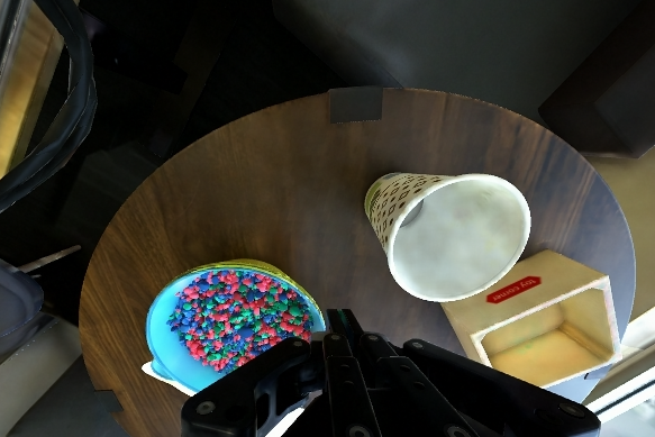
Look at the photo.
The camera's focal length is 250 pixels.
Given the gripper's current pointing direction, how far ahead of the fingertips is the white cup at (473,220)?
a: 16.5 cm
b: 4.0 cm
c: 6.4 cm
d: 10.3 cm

b

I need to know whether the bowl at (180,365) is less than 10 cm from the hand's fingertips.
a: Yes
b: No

b

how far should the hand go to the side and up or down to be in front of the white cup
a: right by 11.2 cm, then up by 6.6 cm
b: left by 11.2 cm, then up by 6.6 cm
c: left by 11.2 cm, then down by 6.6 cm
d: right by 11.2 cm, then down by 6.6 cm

a

